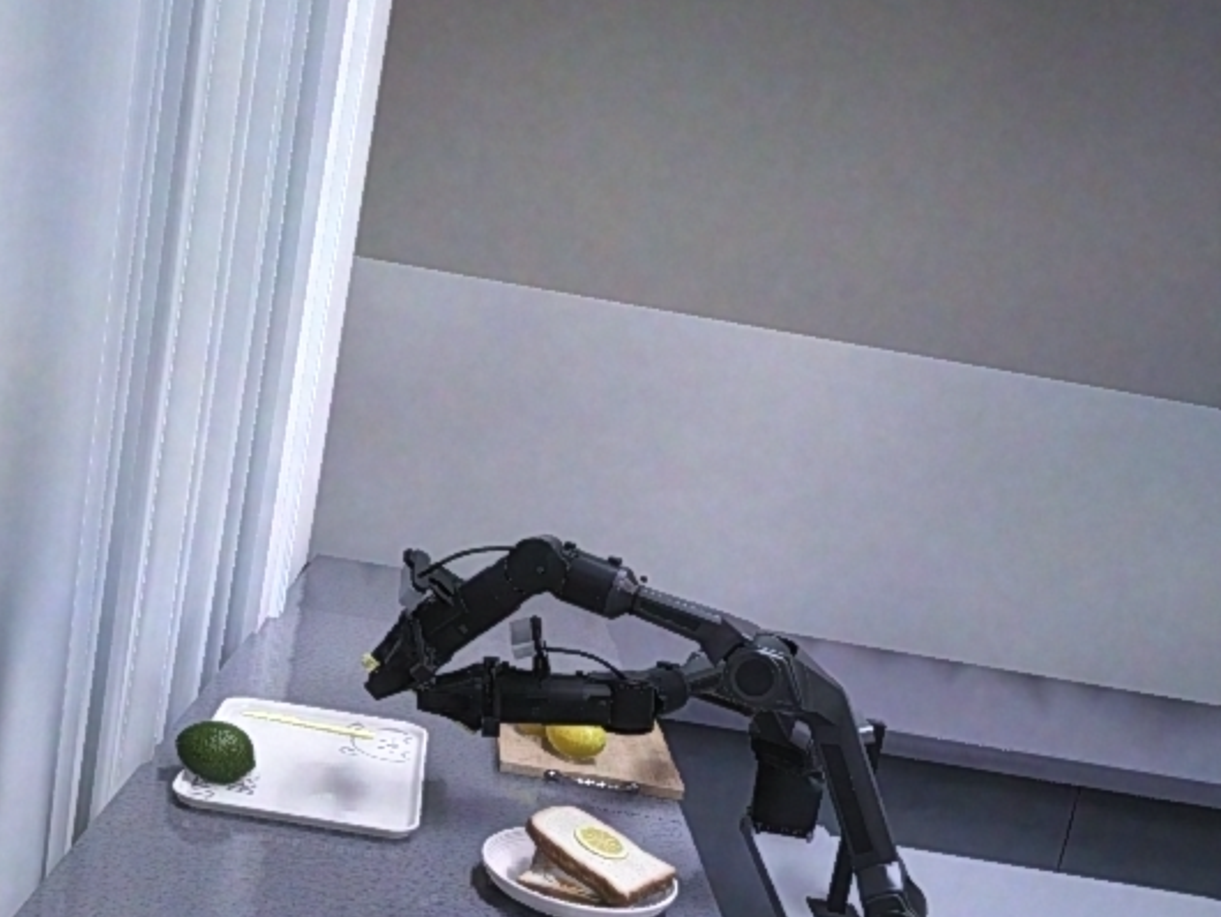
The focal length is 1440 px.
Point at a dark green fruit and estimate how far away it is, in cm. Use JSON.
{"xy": [229, 763], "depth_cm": 153.9}
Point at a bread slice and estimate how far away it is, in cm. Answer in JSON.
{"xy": [641, 874], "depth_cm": 140.3}
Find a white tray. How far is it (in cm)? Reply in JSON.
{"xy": [383, 775], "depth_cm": 167.9}
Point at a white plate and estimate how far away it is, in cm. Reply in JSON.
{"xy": [505, 851], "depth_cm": 148.3}
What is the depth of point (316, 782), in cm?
161.9
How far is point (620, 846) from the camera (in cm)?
143.6
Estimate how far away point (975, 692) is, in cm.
268.9
